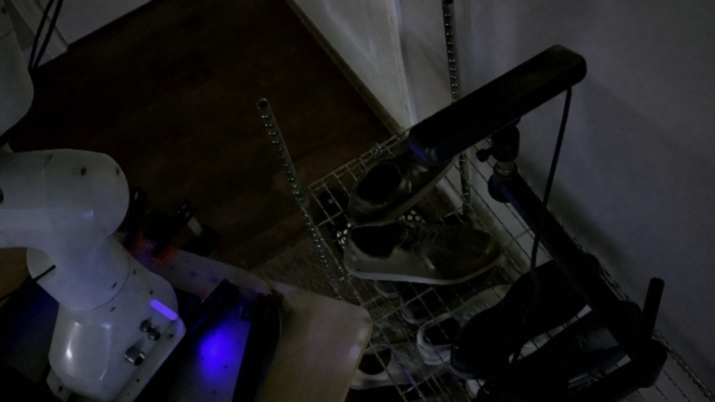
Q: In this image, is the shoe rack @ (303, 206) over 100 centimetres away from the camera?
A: yes
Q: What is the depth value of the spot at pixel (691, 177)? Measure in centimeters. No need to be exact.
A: 112
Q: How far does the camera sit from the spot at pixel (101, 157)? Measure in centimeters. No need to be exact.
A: 92
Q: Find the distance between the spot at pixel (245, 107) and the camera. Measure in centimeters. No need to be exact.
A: 256
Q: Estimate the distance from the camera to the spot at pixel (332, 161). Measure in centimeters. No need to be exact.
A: 240
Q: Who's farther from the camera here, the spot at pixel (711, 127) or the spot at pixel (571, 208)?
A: spot at pixel (571, 208)
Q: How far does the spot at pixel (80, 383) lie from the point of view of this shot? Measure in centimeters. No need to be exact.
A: 112
